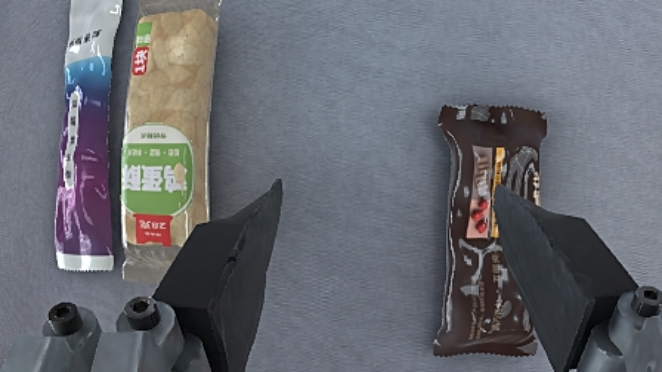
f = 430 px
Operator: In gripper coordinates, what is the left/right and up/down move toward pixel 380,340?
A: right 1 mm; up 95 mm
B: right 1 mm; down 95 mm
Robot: B
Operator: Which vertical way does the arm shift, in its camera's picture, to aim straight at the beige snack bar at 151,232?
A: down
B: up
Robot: A
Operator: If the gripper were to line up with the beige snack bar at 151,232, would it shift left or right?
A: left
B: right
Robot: A
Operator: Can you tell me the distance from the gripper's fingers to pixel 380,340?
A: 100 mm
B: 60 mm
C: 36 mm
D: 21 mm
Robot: A
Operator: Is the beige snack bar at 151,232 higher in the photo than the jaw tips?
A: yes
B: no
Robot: B
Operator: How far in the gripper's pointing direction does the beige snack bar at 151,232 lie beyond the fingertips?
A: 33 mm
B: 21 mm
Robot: A
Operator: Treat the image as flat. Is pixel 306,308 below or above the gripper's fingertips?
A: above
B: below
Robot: B
